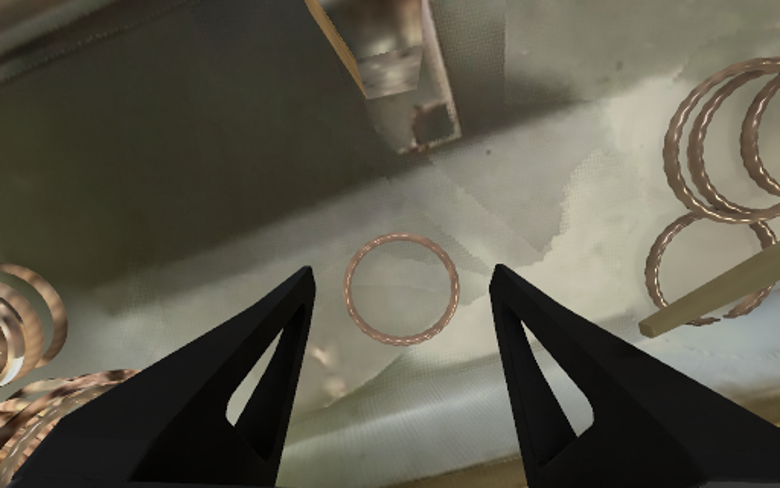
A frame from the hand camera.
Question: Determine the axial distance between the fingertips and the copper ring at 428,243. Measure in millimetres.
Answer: Approximately 19 millimetres.

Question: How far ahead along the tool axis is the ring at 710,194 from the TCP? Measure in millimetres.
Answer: 26 millimetres or so.

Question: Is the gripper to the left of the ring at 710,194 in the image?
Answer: yes

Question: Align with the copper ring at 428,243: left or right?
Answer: Right, no doubt.

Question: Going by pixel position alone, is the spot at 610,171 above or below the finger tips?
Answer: The spot at 610,171 appears above the finger tips in the picture.

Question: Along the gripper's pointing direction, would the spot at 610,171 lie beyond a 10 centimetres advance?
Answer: no

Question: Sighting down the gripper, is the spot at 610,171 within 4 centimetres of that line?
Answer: no

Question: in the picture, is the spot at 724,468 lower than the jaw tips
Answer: Yes.

